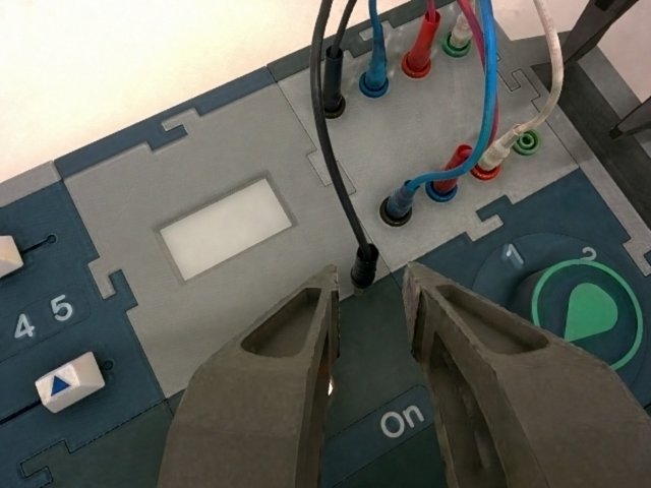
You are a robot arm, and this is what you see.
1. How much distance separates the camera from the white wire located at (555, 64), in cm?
About 13.7 cm
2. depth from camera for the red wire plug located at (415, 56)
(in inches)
About 8.3 in
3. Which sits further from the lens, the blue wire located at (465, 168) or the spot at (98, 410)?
The spot at (98, 410)
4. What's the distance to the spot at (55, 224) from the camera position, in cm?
About 19.2 cm
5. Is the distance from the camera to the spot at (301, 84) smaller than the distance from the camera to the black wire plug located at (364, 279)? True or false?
False
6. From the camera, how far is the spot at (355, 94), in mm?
About 215 mm
